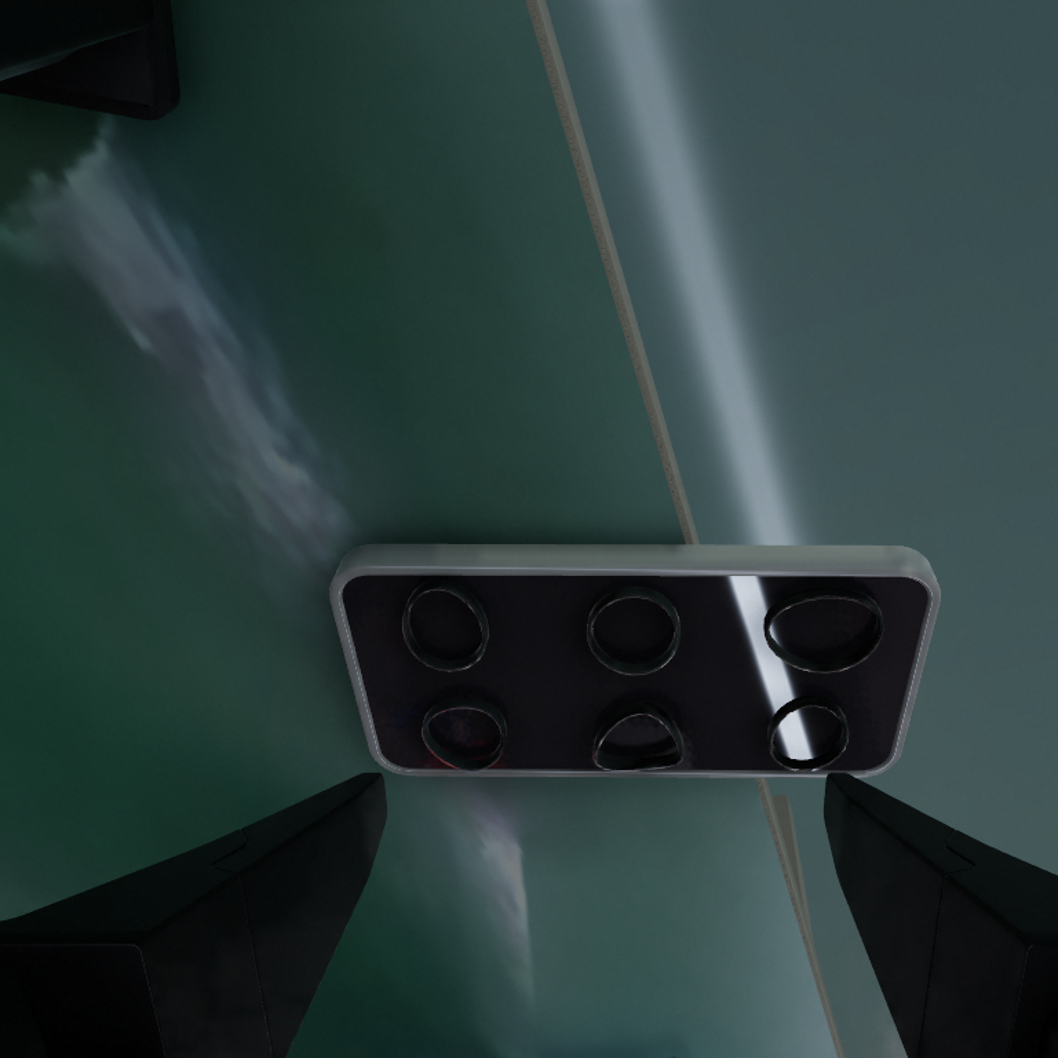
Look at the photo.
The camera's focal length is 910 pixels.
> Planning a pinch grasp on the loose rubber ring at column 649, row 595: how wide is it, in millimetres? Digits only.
25
